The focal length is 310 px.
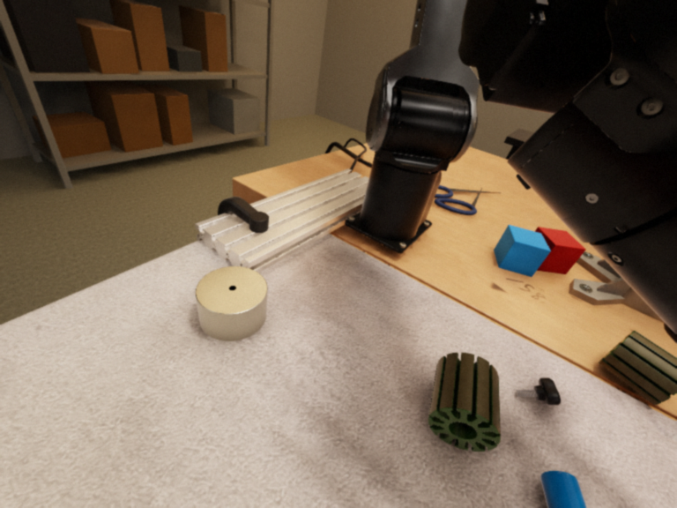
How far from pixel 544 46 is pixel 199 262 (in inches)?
11.09

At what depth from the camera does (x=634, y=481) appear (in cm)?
19.6

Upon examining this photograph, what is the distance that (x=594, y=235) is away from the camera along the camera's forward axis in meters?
0.113

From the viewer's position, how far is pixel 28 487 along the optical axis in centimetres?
14.6

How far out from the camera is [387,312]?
0.906ft

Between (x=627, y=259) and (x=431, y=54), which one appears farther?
(x=431, y=54)

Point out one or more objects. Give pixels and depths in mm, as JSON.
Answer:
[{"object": "silver round metal block", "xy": [231, 301], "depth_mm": 217}, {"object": "black knob screw", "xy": [544, 393], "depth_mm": 221}, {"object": "scissors", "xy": [439, 201], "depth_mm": 482}, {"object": "ribbed cylinder", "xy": [471, 408], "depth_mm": 173}]

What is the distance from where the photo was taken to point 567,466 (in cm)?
19.6

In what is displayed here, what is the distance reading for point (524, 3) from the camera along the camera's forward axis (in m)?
0.118

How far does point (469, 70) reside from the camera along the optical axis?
283mm

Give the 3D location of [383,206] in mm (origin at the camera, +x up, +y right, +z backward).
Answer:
(51, 48, -334)

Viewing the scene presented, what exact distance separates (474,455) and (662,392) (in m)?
0.168

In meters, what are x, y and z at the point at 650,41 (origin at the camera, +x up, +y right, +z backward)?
(0.052, 0.076, -0.075)

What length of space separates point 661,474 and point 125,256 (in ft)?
5.185

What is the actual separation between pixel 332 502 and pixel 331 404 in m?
0.052

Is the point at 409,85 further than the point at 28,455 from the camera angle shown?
Yes

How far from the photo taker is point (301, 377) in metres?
0.213

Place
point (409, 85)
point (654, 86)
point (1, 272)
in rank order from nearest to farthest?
point (654, 86)
point (409, 85)
point (1, 272)
